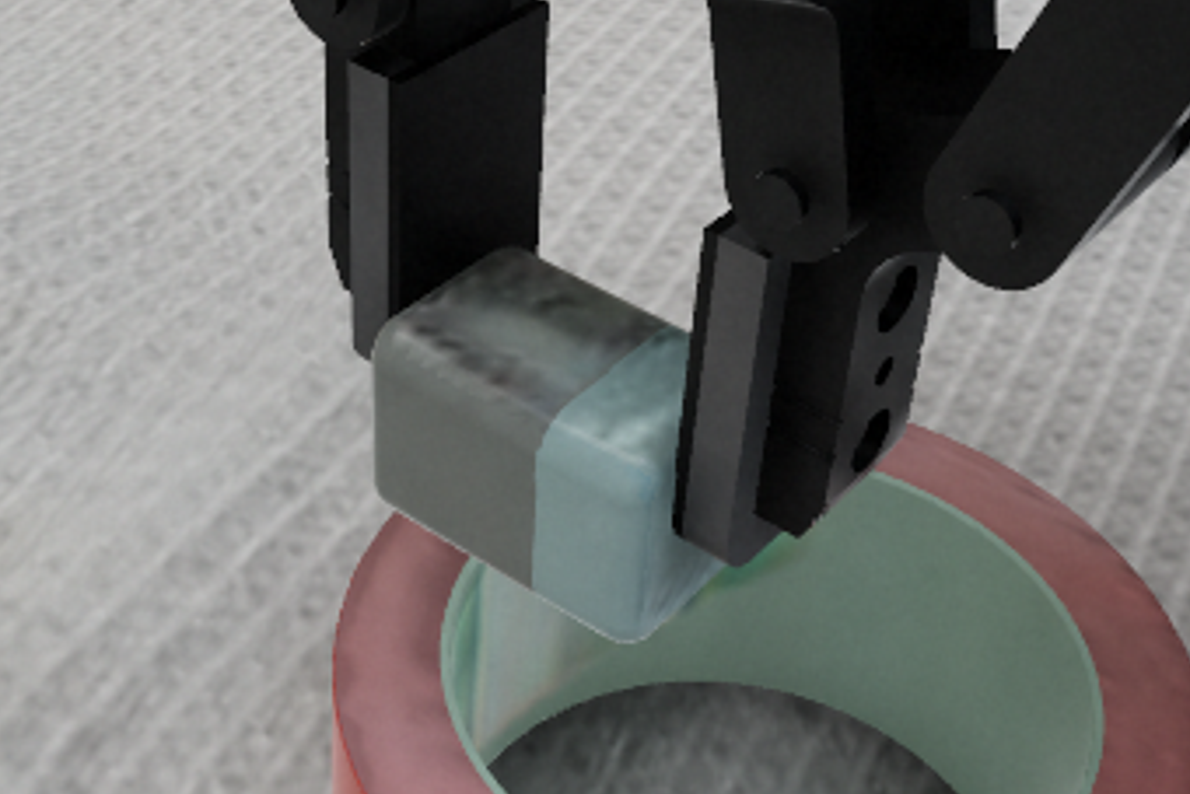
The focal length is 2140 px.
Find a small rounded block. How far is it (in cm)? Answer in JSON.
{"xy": [589, 575], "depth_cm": 20.1}
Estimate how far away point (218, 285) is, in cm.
39.1
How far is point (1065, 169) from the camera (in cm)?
15.3
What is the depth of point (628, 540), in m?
0.20
